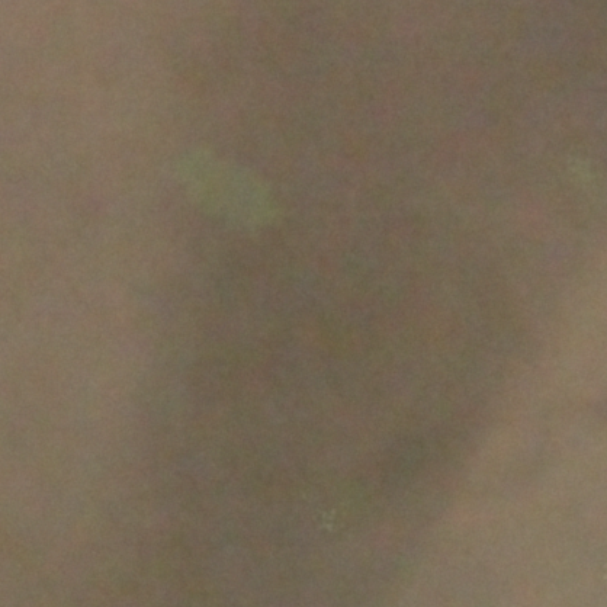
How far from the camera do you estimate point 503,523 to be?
0.348 feet

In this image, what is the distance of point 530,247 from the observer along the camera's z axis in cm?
10.6

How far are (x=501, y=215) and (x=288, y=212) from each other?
0.048ft

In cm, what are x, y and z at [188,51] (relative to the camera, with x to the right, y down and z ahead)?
(-0.7, -1.4, 9.6)

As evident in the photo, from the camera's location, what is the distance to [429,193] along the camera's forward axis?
0.103 meters

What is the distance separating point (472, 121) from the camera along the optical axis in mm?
104

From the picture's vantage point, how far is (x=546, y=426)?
0.107 metres

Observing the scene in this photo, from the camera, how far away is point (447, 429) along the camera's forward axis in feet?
0.342

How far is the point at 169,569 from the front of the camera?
97 millimetres

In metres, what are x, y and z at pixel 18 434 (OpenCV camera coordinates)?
(-0.016, 0.007, 0.093)

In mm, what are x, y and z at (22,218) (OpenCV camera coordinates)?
(-15, -5, 93)

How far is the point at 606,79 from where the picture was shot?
0.108 m

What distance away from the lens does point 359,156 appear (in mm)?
101
